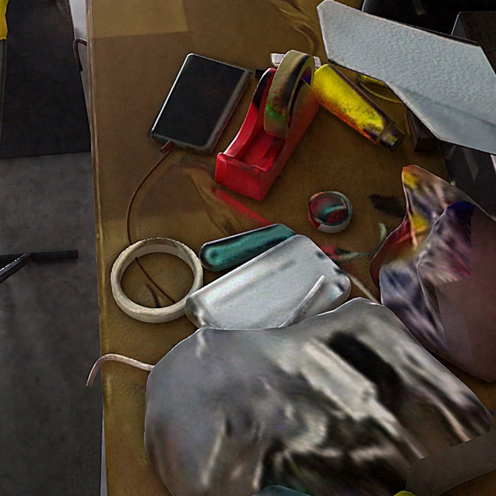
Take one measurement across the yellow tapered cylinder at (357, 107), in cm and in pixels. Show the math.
Physical span: about 4.0 cm
Edge pixels: (345, 122), (368, 96)
Span in pixels = sqrt((368 - 345)^2 + (122 - 96)^2) = 35 px
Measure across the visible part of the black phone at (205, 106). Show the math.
Physical span: about 8.0 cm
Edge pixels: (170, 90), (229, 118)
Span in pixels = sqrt((229 - 170)^2 + (118 - 90)^2) = 65 px
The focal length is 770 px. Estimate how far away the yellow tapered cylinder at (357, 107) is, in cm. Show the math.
Distance = focal length * physical span / span in pixels = 770 * 4.0 / 35 = 88.0 cm
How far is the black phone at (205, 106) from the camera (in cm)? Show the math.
Distance = focal length * physical span / span in pixels = 770 * 8.0 / 65 = 94.8 cm
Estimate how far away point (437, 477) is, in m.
0.622
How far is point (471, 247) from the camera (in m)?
0.711
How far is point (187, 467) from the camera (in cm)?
63.9
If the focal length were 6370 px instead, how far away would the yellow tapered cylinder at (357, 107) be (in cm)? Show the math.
Distance = focal length * physical span / span in pixels = 6370 * 4.0 / 35 = 728.0 cm
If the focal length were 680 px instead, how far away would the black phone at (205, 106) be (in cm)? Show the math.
Distance = focal length * physical span / span in pixels = 680 * 8.0 / 65 = 83.7 cm
